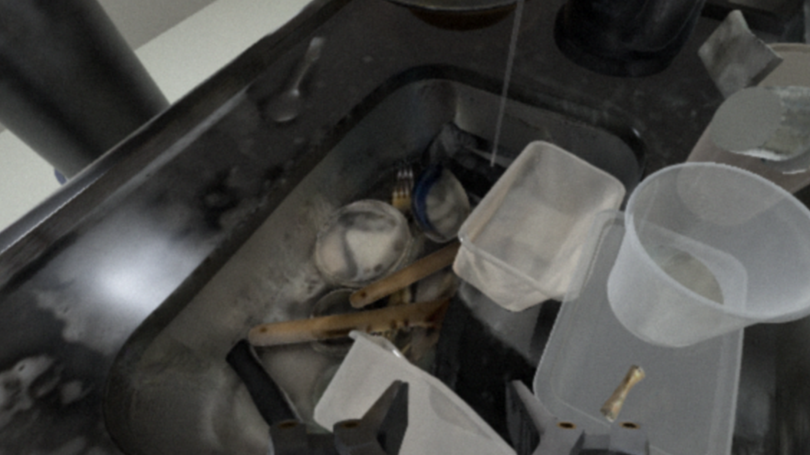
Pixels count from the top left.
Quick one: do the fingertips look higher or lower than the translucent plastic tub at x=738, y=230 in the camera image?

The fingertips are lower in the camera image.

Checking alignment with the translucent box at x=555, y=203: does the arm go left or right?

Right.

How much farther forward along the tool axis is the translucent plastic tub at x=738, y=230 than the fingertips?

6.7 cm ahead.

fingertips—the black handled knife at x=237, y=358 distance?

Around 26.6 cm to the black handled knife.

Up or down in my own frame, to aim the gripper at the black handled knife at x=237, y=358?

Shift down.

